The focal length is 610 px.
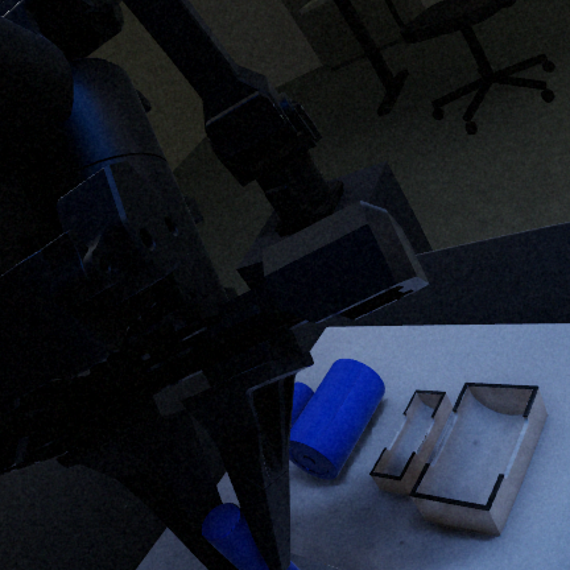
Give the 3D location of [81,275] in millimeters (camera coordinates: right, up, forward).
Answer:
(-47, 3, 135)

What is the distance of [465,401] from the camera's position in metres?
0.277

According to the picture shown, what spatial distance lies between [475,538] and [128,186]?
0.643 feet

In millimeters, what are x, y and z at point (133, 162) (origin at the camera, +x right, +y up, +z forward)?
(-52, 44, 207)

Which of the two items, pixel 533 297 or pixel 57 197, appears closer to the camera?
pixel 57 197

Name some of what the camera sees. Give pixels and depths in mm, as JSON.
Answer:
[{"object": "large blue cylinder", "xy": [321, 445], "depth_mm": 290}, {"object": "blue upright cylinder", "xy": [222, 532], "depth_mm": 192}]

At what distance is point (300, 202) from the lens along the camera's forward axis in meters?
0.584

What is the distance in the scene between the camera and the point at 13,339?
141mm

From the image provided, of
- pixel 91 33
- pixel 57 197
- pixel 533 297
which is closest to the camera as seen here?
pixel 57 197

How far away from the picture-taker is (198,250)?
0.212 metres

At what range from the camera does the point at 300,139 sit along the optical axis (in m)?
0.594

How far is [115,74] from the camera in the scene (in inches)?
8.70

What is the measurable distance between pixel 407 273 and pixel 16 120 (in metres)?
0.120

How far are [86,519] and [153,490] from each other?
24.1 cm

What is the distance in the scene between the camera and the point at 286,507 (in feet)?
0.687

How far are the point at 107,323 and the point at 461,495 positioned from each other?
0.183m

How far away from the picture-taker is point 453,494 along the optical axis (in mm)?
254

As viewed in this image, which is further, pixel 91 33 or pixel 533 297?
pixel 533 297
